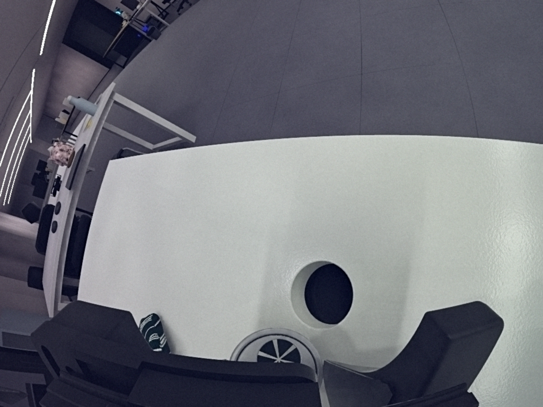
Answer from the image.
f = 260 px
> What depth does the camera see the spot at (366, 178) at?
0.186 metres
> Range to the spot at (296, 90)?
1.319 metres
> camera to the spot at (511, 295) distance pls
0.101 metres
